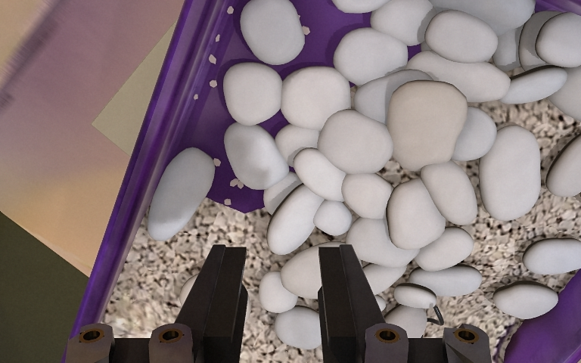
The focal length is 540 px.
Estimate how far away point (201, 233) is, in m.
0.264
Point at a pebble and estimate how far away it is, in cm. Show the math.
Position in the image: (330, 218)
Edge pixels: (318, 207), (350, 227)
Span in pixels = √((350 − 318)² + (227 − 207)²) = 38 px
Actual span ≈ 1.7 cm
Distance = focal length × actual span / span in pixels = 540 × 1.7 / 38 = 24.2 cm
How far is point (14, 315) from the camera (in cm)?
86.1
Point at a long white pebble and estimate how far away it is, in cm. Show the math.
Position in the image: (190, 178)
Edge pixels: (156, 240), (201, 150)
Span in pixels = √((201 − 156)² + (240 − 150)²) = 101 px
Actual span ≈ 4.8 cm
Distance = focal length × actual span / span in pixels = 540 × 4.8 / 101 = 25.7 cm
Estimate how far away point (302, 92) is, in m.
0.229
